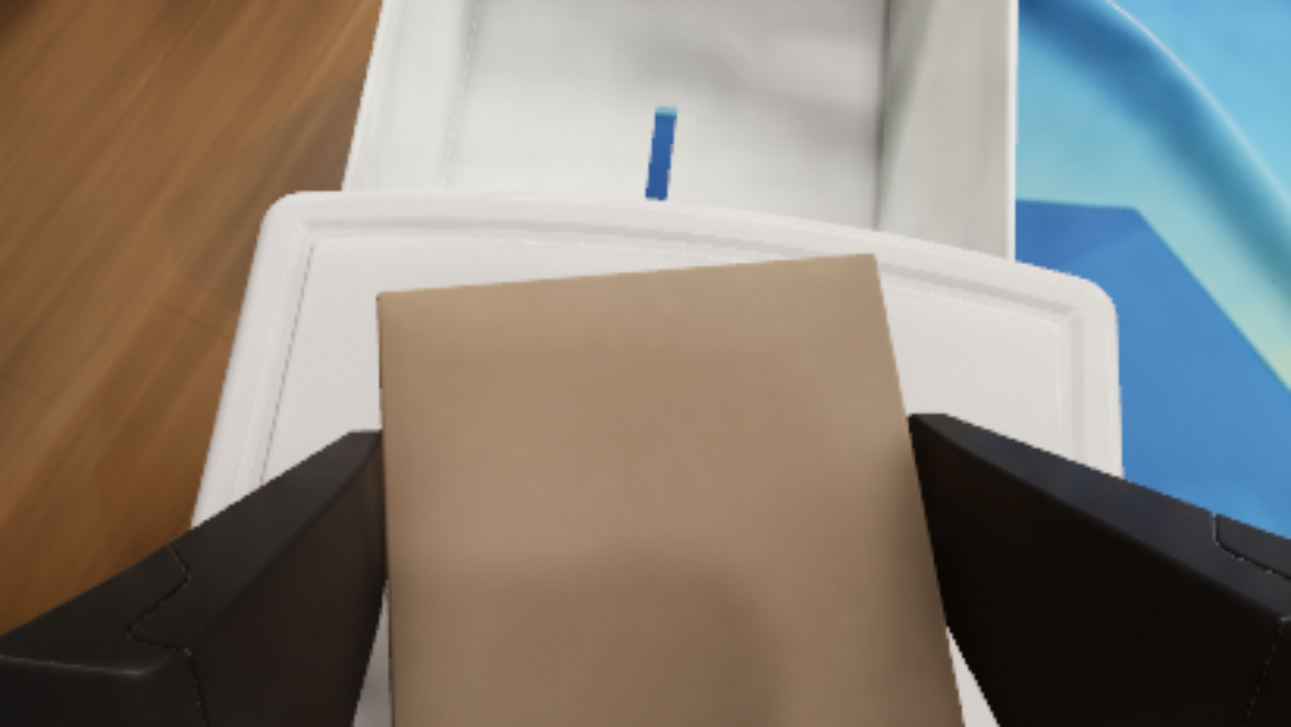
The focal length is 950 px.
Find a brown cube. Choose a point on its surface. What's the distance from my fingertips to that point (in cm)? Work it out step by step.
Where the fingertips would meet: at (626, 466), depth: about 11.2 cm
Brown cube: at (659, 618), depth: about 10.0 cm
Forward = object depth - fingertip depth = 10.0 - 11.2 = -1.2 cm
Right of the fingertips: about 0.2 cm
Down from the fingertips: about 1.5 cm
Straight-line distance = sqrt(forward^2 + right^2 + down^2) = sqrt((-1.2)^2 + 0.2^2 + 1.5^2) = 1.9 cm
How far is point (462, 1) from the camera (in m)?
0.300
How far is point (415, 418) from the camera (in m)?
0.107
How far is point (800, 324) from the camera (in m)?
0.109
